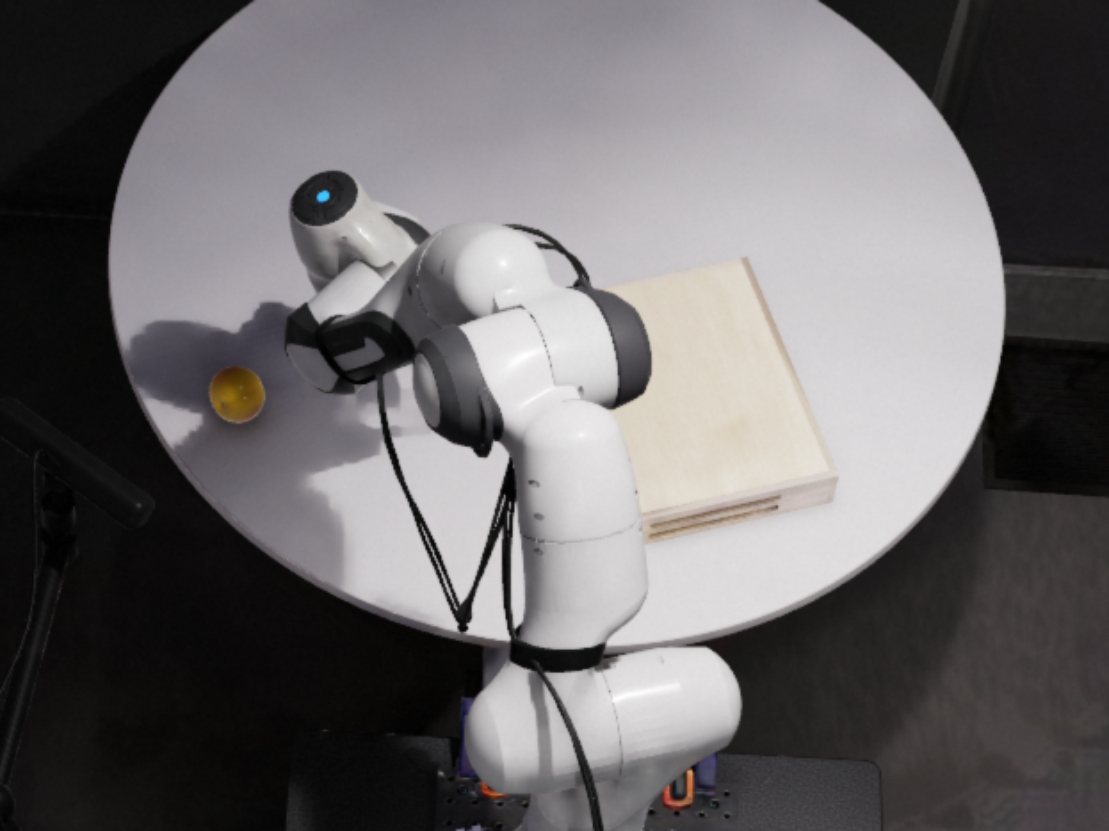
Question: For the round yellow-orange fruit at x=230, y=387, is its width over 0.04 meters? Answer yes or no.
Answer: Yes

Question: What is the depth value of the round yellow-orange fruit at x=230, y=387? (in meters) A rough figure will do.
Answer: The round yellow-orange fruit at x=230, y=387 sits about 4.4 meters away.

